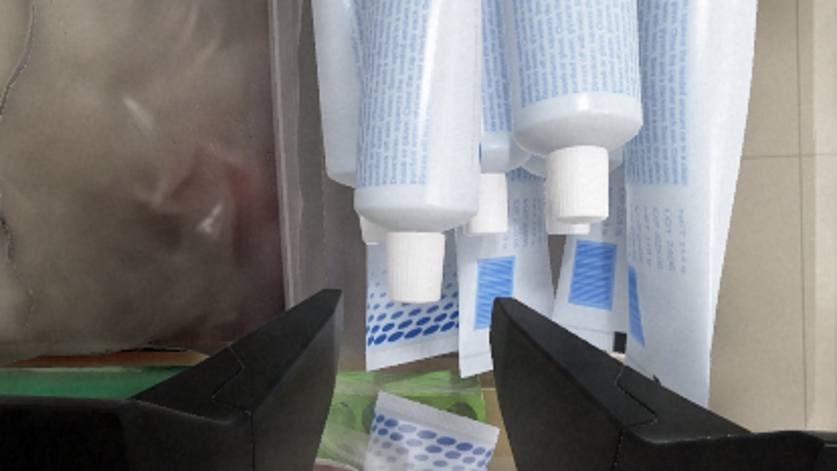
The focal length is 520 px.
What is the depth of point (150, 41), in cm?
18.2
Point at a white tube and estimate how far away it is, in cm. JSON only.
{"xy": [423, 43], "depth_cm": 13.7}
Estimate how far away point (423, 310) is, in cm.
22.0
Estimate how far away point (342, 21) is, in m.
0.17
